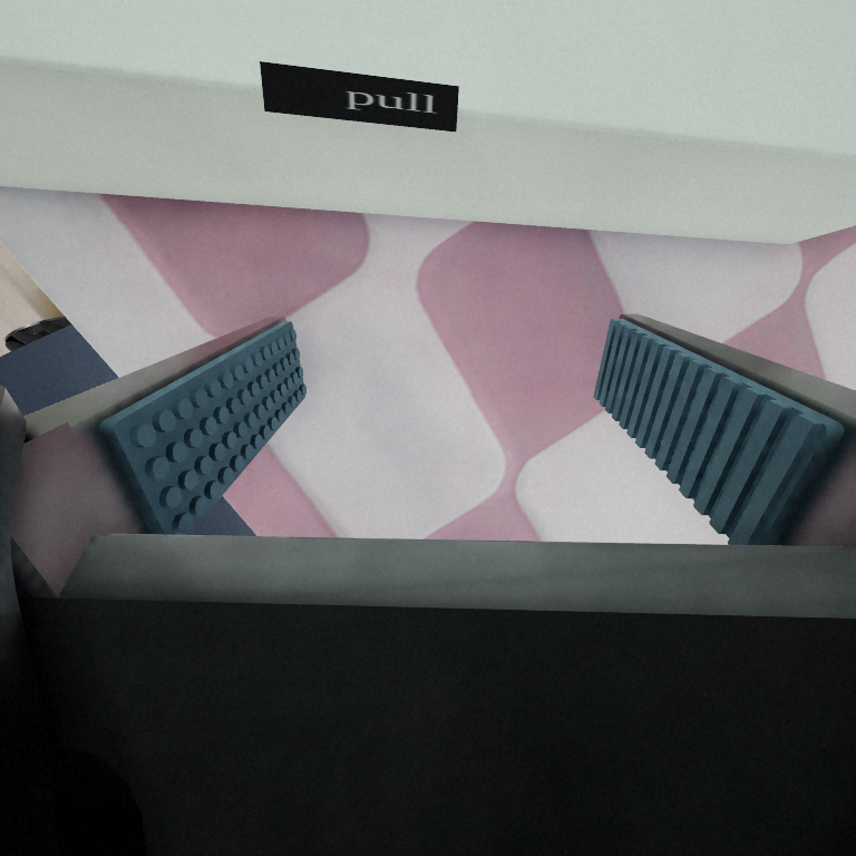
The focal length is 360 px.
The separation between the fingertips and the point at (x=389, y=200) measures 47 millimetres.
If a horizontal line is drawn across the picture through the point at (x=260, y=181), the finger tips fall below it.
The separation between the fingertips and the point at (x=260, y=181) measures 68 millimetres.
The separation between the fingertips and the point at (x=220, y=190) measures 80 millimetres.
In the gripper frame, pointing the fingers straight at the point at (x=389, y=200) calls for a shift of 19 millimetres left and 40 millimetres up.
